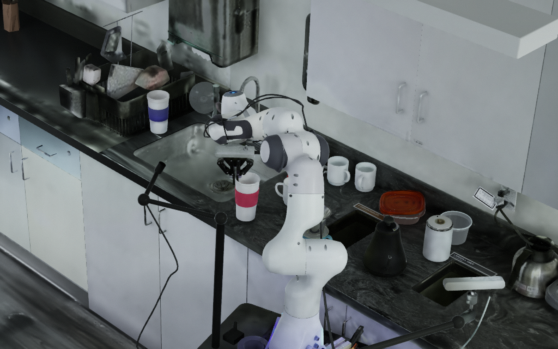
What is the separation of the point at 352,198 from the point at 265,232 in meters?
0.407

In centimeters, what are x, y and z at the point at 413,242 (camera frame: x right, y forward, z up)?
(47.5, 414.7, -24.1)

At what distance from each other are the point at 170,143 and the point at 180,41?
41.3 cm

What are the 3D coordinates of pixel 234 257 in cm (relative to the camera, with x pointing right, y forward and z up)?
(-16.1, 425.7, -29.9)

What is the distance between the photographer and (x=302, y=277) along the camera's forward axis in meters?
3.611

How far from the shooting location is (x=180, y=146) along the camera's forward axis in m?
4.832

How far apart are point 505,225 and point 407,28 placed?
0.854 m

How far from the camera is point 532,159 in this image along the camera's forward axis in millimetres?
3507

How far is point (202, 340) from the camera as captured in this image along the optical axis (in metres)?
4.599

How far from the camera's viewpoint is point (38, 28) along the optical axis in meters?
5.601

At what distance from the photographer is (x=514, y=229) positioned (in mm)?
4068

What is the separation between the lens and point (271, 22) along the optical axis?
4578 millimetres

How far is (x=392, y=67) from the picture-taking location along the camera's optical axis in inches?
148.25

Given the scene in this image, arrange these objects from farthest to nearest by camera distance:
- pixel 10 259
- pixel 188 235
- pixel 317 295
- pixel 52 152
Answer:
pixel 10 259 → pixel 52 152 → pixel 188 235 → pixel 317 295

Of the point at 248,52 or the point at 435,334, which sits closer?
the point at 435,334

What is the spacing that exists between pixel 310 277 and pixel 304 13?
1274 mm

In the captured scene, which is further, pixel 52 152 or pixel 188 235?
pixel 52 152
